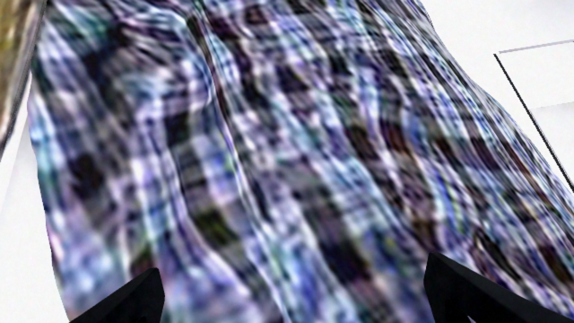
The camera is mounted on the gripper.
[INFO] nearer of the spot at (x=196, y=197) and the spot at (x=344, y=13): the spot at (x=196, y=197)
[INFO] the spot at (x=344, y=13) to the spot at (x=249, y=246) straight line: 6.6 inches
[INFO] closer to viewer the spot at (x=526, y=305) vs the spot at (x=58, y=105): the spot at (x=526, y=305)
